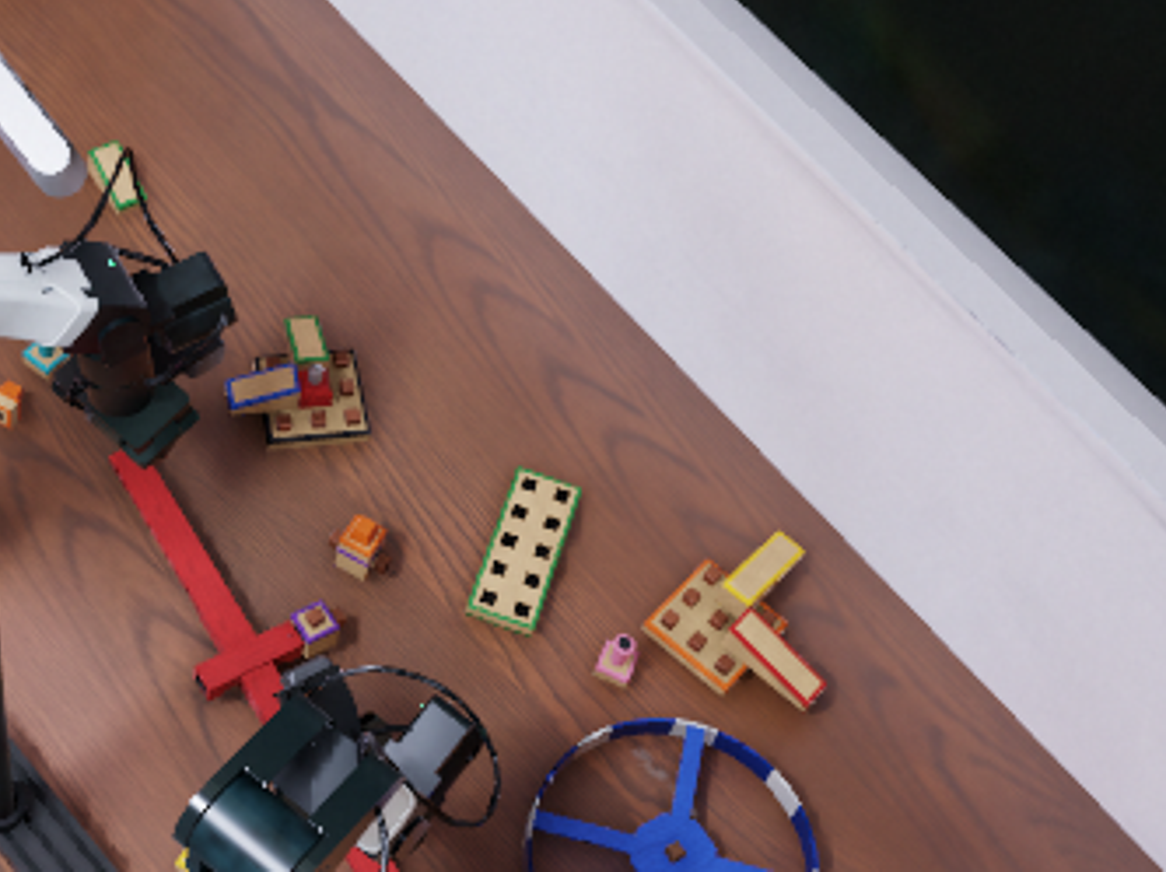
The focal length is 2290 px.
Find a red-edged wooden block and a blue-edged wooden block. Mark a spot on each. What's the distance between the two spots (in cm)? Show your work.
Red-edged wooden block: pixel (761, 649), depth ≈ 204.3 cm
Blue-edged wooden block: pixel (239, 393), depth ≈ 211.0 cm
Difference across the image ≈ 52.6 cm
Depth difference = 211.0 - 204.3 = 6.7 cm
Distance = √(difference across the image² + depth difference²) = √(52.6² + 6.7²) = 53.0 cm
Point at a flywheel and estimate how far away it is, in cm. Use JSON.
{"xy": [674, 831], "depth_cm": 194.7}
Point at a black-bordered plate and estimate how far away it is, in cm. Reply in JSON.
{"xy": [309, 432], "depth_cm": 211.9}
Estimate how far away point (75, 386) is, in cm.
186.9
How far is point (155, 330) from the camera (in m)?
1.823
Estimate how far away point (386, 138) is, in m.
2.352
